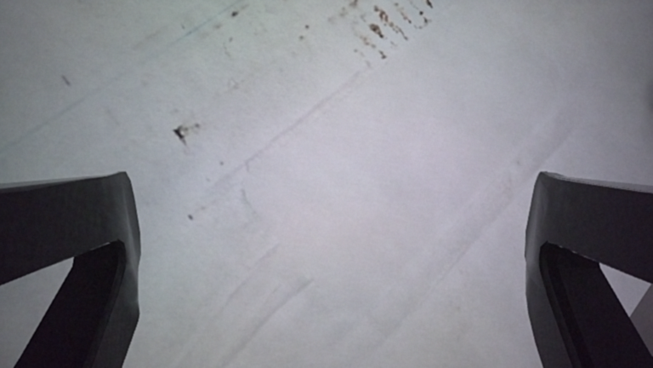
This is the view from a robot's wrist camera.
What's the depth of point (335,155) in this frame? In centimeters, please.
29.7 cm

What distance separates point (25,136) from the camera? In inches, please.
9.7 in

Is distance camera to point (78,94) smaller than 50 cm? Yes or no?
Yes

